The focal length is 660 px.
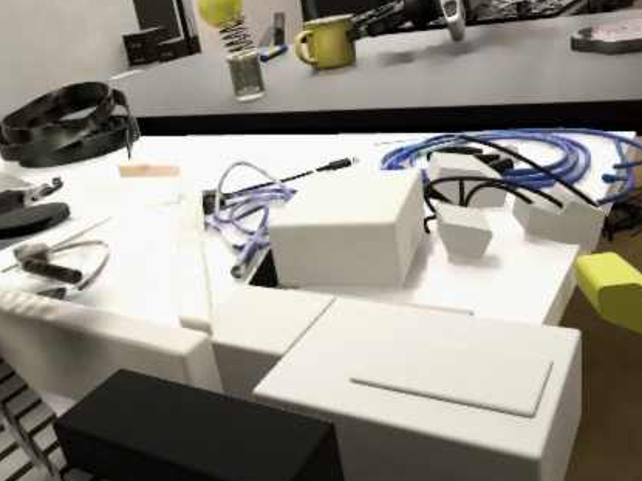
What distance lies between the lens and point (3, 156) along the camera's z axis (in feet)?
3.25

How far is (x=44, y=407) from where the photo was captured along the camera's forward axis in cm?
33.8

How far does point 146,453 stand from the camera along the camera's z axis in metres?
0.26

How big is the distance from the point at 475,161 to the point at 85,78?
239.6 cm

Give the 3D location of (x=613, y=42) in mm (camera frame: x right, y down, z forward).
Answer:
(407, -276, 945)

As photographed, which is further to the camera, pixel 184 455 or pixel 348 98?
pixel 348 98

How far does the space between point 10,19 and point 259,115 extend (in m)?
1.73

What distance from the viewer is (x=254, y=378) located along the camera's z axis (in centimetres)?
34.4

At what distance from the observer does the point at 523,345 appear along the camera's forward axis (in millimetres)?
306

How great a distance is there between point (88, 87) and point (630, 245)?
161.9cm

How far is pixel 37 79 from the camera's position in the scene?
2.40 metres

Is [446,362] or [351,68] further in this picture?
[351,68]

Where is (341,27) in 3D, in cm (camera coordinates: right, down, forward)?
(3.6, -38.4, 119.8)

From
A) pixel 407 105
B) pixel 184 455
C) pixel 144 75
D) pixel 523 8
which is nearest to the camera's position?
pixel 184 455

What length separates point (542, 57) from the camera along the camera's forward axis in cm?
101.7

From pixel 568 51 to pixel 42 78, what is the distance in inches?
78.78

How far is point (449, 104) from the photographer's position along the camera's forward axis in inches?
33.11
